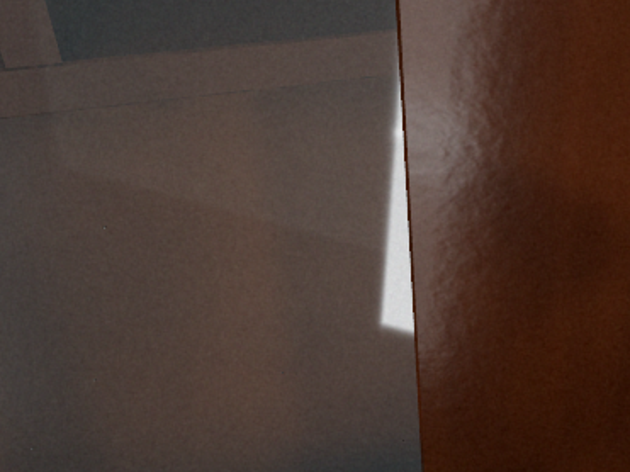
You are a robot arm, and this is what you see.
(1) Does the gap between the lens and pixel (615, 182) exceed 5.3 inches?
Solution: no
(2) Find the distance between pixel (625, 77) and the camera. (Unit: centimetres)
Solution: 6.4 centimetres from the camera.
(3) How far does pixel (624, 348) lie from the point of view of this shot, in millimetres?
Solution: It's about 76 millimetres away.
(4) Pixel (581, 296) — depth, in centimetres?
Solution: Depth: 7.4 centimetres.
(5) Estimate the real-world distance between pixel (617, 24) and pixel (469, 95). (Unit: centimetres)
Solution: About 1.2 centimetres, straight-line.
